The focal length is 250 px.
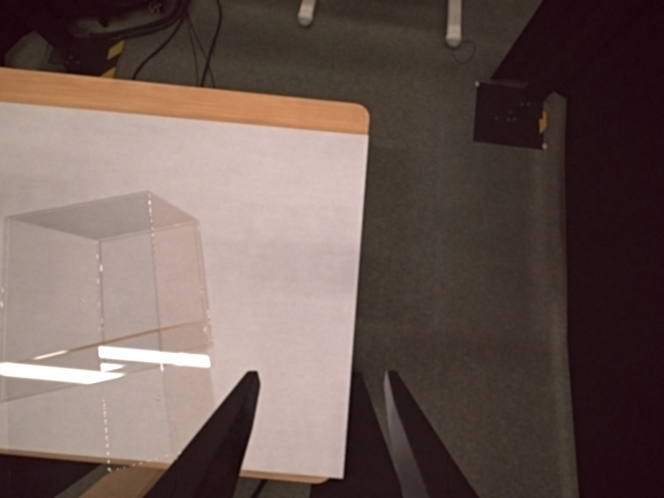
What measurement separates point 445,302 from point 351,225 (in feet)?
2.71

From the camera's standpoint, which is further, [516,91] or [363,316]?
[516,91]

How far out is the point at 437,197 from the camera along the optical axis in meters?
1.13

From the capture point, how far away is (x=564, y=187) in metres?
1.13

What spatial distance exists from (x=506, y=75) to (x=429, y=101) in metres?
0.38

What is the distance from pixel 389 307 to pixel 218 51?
150.3cm

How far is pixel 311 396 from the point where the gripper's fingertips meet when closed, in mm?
286

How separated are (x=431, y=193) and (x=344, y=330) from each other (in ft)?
3.15

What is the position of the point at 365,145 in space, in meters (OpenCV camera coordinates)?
(0.059, -0.172, 0.423)

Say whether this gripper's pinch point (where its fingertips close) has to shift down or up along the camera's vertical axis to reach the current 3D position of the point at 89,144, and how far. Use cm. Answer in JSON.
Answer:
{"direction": "up", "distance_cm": 22.6}

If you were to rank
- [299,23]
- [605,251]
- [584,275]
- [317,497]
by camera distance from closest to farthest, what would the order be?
[317,497], [605,251], [584,275], [299,23]

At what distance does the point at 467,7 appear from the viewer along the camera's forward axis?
1.34m

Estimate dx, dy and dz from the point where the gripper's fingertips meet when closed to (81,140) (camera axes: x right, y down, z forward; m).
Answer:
(-0.405, -0.232, 0.325)

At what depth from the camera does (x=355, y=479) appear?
396 millimetres

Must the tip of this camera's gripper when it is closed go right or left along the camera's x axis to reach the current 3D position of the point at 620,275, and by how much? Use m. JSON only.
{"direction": "right", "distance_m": 0.968}

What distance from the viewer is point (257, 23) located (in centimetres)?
133.3

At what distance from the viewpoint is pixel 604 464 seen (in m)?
0.78

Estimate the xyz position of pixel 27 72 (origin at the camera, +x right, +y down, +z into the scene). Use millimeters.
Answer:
(-554, -322, 484)

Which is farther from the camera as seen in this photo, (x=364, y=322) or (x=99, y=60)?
(x=99, y=60)

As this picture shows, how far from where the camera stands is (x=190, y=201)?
0.41m

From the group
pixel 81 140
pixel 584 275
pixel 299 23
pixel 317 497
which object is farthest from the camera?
pixel 299 23

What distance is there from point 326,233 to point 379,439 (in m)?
0.45

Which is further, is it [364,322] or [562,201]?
[562,201]

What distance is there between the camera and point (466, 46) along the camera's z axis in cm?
128.9

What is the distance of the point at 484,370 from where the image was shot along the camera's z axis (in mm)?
986

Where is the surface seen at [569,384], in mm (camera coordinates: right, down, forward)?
(947, 537, 969)

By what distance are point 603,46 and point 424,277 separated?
3.780 ft
